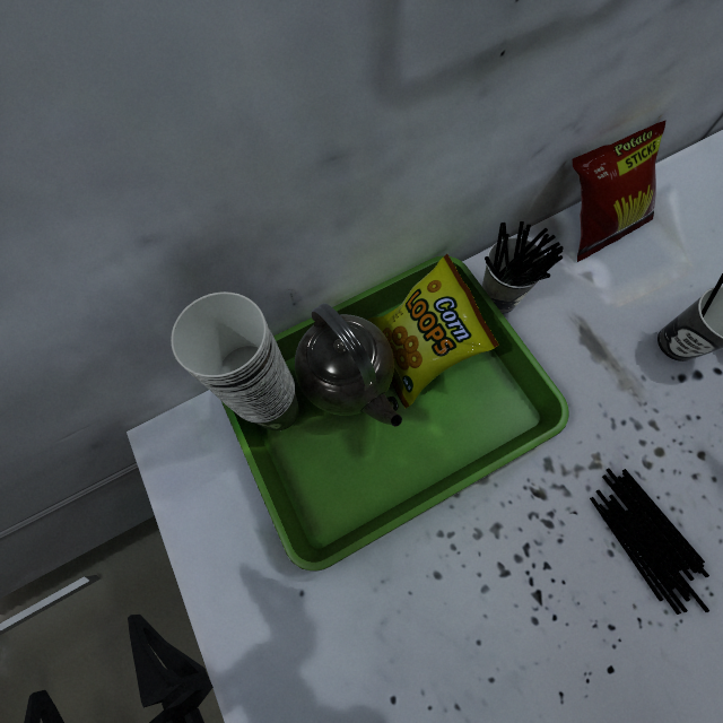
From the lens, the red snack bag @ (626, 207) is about 22 in away.
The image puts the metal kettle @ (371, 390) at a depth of 19 in.
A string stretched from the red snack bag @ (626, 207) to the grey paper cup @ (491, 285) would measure 9 in.
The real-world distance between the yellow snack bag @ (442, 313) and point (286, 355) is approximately 8 in.
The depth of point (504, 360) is 22 in.
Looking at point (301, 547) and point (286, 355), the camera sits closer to point (301, 547).
